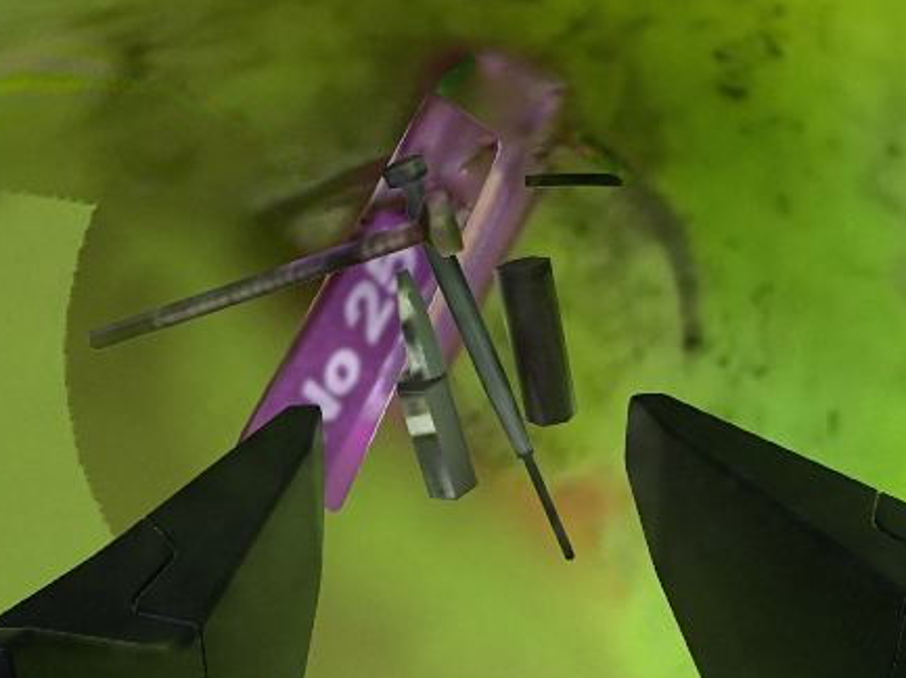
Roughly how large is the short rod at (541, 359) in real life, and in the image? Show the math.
Physical size ≈ 2.9 cm
Opposite edges: (519, 257), (556, 424)
Size in pixels = √((556 - 519)² + (424 - 257)²) = 171 px
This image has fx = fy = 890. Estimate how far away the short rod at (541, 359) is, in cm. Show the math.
Depth = focal length × physical size / size in pixels = 890 × 2.9 / 171 = 15.1 cm
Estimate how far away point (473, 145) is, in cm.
13.9
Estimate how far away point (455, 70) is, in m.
0.14
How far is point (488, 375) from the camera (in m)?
0.14
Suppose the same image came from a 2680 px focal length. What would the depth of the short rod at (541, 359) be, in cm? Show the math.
Depth = focal length × physical size / size in pixels = 2680 × 2.9 / 171 = 45.5 cm
